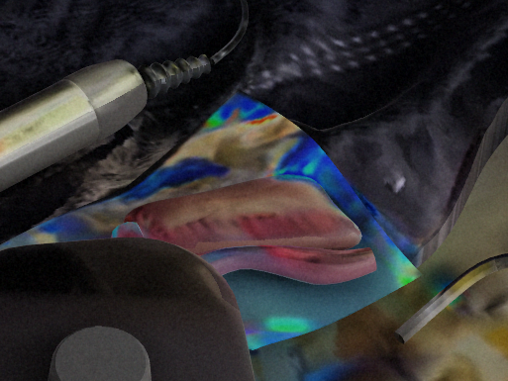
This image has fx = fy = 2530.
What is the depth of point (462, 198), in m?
0.750
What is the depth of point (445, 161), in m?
0.749
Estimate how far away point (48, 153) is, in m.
0.734
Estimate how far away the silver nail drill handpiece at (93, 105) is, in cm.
73.8
